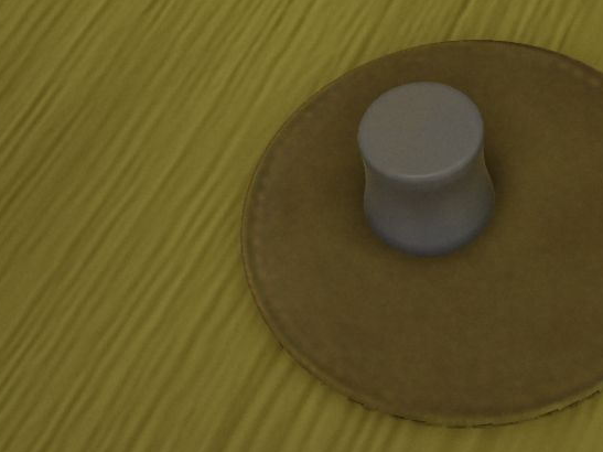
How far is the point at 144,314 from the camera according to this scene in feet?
0.780

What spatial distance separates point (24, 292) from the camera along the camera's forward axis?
9.71 inches

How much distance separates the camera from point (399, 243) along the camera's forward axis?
9.05 inches

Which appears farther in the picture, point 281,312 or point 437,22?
point 437,22

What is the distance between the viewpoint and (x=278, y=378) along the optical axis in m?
0.224

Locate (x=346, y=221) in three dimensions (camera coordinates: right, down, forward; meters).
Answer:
(0.010, -0.001, 0.239)

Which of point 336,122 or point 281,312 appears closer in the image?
point 281,312

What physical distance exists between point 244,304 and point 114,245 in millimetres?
37

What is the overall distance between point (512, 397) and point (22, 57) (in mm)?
163

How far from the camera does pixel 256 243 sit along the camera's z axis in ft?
0.787

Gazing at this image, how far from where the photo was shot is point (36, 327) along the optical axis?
9.48 inches

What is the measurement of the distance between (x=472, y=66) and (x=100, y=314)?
4.18 inches

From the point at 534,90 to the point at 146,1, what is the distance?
0.111 m

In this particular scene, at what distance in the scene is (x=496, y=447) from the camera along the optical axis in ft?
0.683

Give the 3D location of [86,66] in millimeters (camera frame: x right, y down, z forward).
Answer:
(-58, -43, 283)

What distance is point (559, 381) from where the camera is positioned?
8.28 inches
